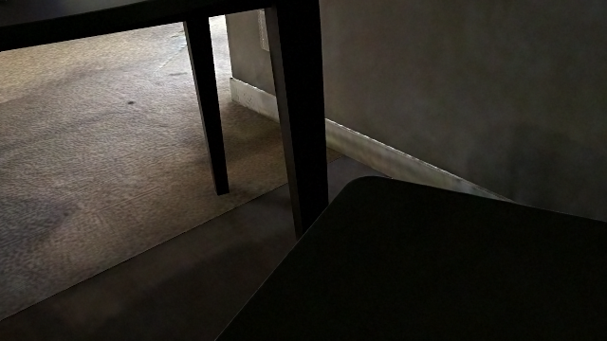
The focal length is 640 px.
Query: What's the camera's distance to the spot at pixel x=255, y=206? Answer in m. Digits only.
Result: 1.68
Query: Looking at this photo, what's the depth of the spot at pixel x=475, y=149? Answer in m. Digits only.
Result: 1.50
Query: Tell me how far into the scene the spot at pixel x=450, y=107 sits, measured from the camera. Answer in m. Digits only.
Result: 1.52
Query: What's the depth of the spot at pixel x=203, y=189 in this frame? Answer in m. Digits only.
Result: 1.77
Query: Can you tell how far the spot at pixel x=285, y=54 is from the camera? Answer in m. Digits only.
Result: 0.86
